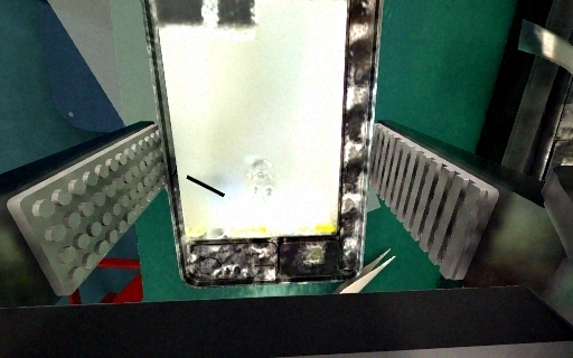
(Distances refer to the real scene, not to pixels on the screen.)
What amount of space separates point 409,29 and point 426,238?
0.13m

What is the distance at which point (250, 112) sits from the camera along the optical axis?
0.277 feet

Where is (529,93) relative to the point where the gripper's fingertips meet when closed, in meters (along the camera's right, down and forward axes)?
(0.127, -0.028, 0.020)

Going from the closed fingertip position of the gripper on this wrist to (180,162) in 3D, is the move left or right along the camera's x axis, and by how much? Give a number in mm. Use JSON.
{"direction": "left", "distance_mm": 31}

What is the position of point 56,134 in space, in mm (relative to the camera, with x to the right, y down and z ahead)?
(-802, -154, 859)

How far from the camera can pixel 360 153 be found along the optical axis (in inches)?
3.61

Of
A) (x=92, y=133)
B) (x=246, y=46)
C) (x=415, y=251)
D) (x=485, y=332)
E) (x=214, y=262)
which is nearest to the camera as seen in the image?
(x=485, y=332)

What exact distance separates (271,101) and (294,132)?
1.3 centimetres

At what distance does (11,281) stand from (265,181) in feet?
0.21

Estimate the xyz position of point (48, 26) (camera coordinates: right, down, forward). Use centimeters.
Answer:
(-51.9, -33.3, 53.7)

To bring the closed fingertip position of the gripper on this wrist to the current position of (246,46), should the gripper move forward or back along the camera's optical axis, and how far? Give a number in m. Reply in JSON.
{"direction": "back", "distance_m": 0.023}

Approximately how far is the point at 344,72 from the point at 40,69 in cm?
113.3

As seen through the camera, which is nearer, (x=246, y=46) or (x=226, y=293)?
(x=246, y=46)

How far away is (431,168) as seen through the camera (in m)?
0.06

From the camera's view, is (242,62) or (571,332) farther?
(242,62)

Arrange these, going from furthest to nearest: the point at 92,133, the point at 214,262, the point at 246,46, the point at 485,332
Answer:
1. the point at 92,133
2. the point at 214,262
3. the point at 246,46
4. the point at 485,332

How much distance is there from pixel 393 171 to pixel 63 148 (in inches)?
45.32

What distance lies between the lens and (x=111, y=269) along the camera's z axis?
1013 millimetres

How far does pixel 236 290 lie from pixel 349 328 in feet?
0.59

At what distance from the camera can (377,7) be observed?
0.08 m

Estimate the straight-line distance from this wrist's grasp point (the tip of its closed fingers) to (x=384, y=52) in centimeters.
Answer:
9.0

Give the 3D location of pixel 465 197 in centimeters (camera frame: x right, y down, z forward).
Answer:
(3.5, 0.4, 4.8)

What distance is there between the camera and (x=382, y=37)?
0.14 meters

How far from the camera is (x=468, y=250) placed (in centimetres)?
4.8

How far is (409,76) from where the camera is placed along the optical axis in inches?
5.53

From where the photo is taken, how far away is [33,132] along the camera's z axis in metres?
0.85
